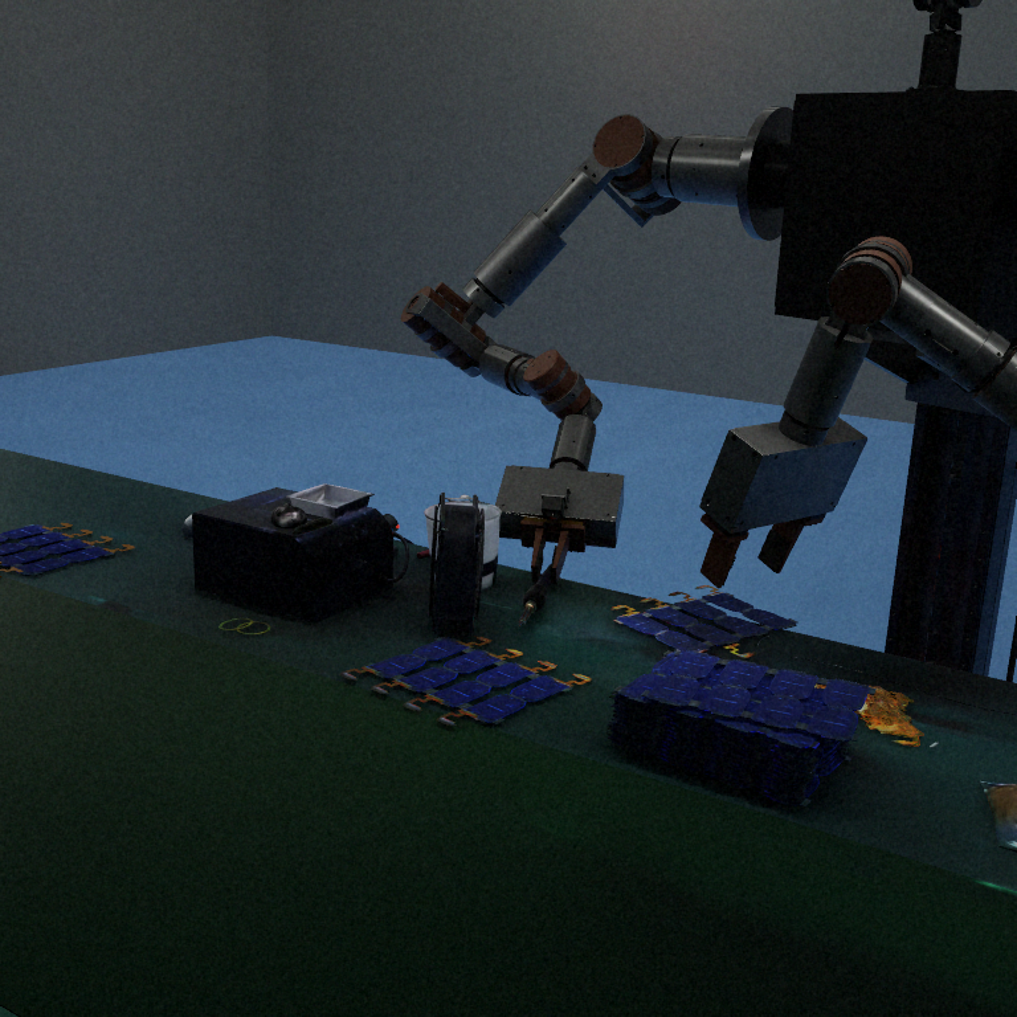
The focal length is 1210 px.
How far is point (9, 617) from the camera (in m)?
1.23
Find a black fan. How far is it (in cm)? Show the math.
Position in the image: (460, 523)
Edges: (430, 562), (483, 566)
Size in the image = sqrt((483 - 430)^2 + (566 - 562)^2) = 53 px
Physical size: about 5.4 cm
Depth = focal length * physical size / size in the image = 1210 * 5.4 / 53 = 123.3 cm
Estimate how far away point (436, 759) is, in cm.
97.7
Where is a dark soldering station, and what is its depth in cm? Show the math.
Position in the image: (233, 562)
Edges: (192, 532), (393, 575)
Size in the image = sqrt((393 - 192)^2 + (575 - 532)^2) = 206 px
Physical size: about 22.1 cm
Depth = focal length * physical size / size in the image = 1210 * 22.1 / 206 = 129.8 cm
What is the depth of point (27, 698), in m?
1.06
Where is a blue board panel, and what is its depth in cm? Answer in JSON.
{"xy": [382, 669], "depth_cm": 113.4}
